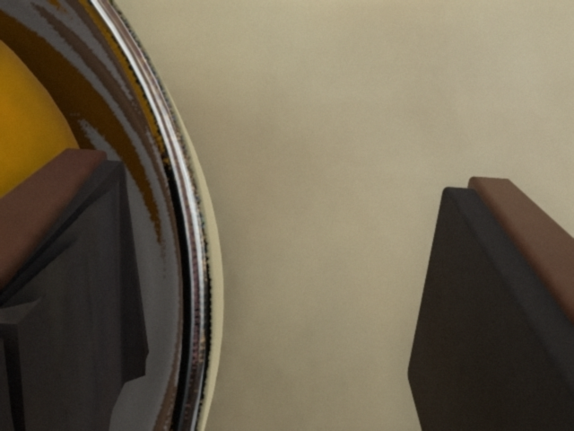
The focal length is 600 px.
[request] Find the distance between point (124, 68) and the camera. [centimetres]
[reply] 6.1 cm
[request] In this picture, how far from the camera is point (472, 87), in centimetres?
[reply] 12.9 cm
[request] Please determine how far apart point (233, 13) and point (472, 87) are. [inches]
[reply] 2.1 in
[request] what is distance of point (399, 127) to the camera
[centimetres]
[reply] 12.8 cm
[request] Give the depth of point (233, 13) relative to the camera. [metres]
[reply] 0.129 m
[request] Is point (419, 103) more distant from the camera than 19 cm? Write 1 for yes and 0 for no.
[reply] 0
